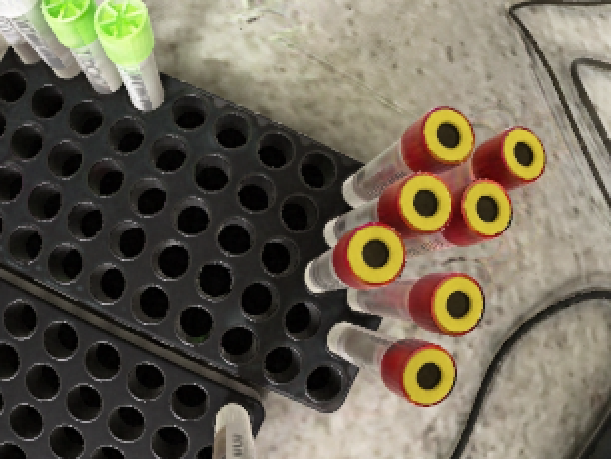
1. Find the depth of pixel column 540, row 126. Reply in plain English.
I'd say 25.6 cm.
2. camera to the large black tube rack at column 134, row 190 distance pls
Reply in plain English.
The camera is 20.5 cm from the large black tube rack at column 134, row 190.
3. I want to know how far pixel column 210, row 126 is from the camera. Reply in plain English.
Approximately 20.5 cm.
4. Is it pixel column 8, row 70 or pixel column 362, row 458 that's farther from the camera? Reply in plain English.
I'd go with pixel column 362, row 458.
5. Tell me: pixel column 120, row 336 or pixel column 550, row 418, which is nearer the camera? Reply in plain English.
Pixel column 120, row 336, by the look of it.
